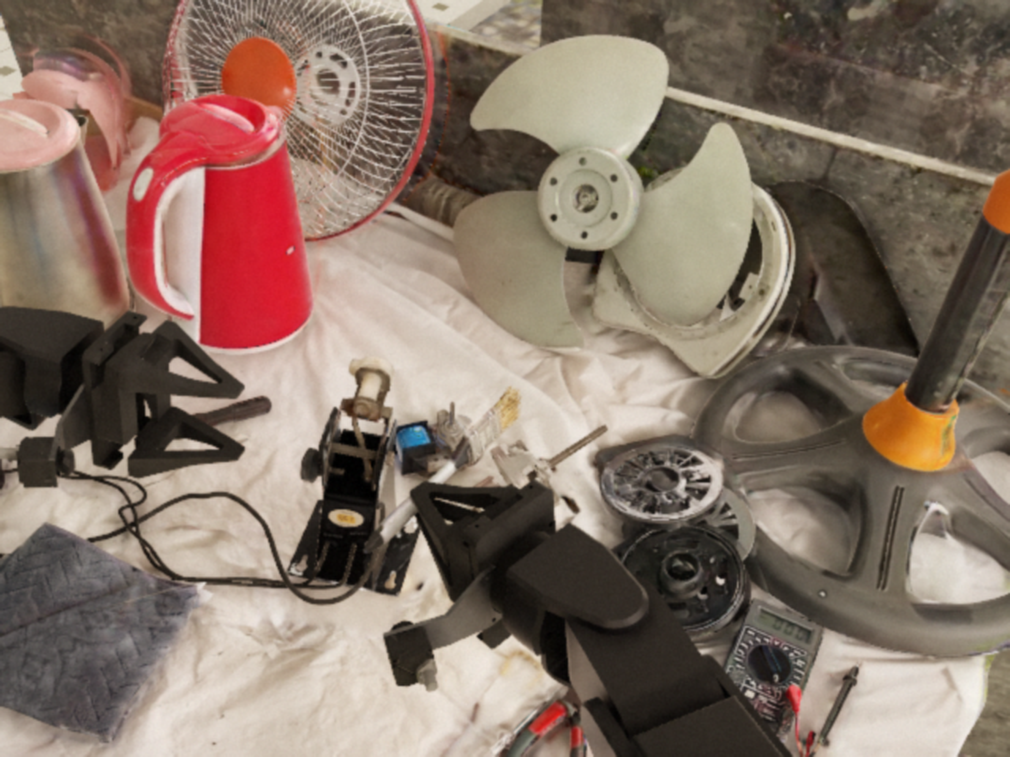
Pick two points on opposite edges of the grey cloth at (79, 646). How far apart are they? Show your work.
Actual size: about 16.1 cm
Edges: (49, 725), (114, 556)
Size in pixels = sqrt((114 - 49)^2 + (725 - 556)^2) = 181 px
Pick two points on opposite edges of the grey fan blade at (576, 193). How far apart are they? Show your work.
Actual size: about 35.3 cm
Edges: (456, 220), (744, 156)
Size in pixels = sqrt((744 - 456)^2 + (220 - 156)^2) = 295 px
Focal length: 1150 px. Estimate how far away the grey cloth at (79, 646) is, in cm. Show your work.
Depth = focal length * actual size / size in pixels = 1150 * 16.1 / 181 = 102.3 cm
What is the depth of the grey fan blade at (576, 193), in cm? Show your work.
Depth = focal length * actual size / size in pixels = 1150 * 35.3 / 295 = 137.6 cm
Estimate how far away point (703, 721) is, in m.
0.590
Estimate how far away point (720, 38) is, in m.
1.863
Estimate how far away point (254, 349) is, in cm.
128.3
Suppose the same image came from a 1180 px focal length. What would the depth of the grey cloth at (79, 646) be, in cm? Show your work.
Depth = focal length * actual size / size in pixels = 1180 * 16.1 / 181 = 105.0 cm
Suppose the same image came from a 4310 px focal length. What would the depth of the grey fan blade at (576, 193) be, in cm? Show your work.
Depth = focal length * actual size / size in pixels = 4310 * 35.3 / 295 = 515.7 cm
